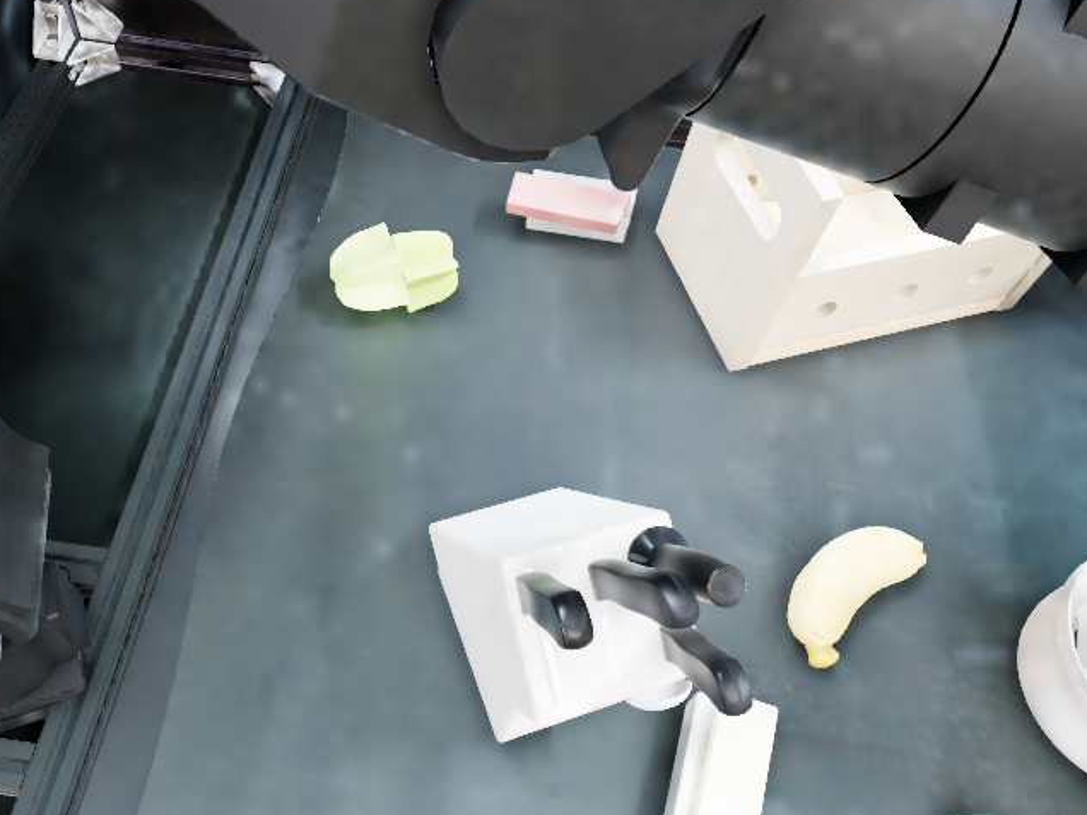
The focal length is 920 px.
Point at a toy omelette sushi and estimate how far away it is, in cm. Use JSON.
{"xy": [713, 776], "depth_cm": 40.0}
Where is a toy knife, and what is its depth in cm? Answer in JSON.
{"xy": [735, 701], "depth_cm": 29.6}
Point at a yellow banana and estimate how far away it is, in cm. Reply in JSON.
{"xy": [869, 561], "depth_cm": 46.1}
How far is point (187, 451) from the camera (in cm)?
48.3
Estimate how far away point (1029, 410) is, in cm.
55.6
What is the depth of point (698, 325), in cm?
57.1
